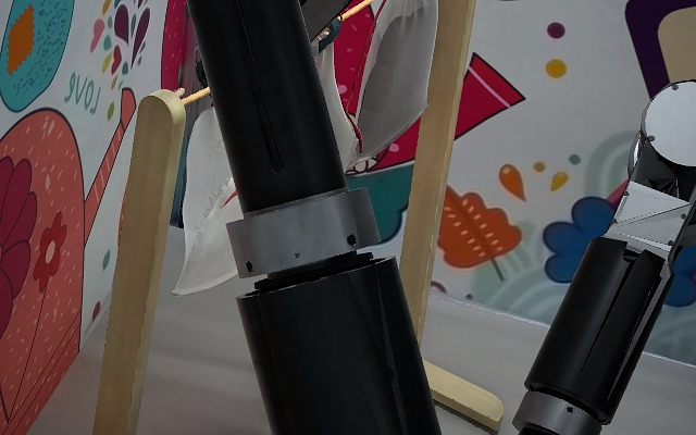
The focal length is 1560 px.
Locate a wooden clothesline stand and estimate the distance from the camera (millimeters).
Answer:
(153, 213), 932 millimeters

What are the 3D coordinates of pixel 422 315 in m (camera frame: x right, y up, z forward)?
(0.066, -0.087, 1.388)

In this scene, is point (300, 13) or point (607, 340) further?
point (607, 340)

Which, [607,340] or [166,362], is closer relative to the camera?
[607,340]

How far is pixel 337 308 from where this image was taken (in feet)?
1.564

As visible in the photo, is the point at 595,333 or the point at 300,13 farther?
the point at 595,333

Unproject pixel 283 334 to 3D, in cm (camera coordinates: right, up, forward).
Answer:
(-2.0, -3.6, 47.9)

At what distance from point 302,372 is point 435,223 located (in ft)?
2.786

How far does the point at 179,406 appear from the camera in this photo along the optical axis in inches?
53.57

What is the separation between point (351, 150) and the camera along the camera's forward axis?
1.134 meters

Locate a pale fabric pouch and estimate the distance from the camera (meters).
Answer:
[402, 73], 1.158 meters

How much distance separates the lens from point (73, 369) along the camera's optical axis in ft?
4.523

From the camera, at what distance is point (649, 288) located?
882 millimetres

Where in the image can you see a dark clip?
(336, 23)

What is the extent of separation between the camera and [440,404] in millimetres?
1415

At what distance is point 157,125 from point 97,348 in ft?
1.777

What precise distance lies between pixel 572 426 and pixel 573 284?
8.6 centimetres

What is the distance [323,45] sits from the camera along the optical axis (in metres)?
1.037

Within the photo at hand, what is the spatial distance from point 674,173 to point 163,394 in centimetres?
59.2

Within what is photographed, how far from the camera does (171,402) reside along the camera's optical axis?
53.64 inches
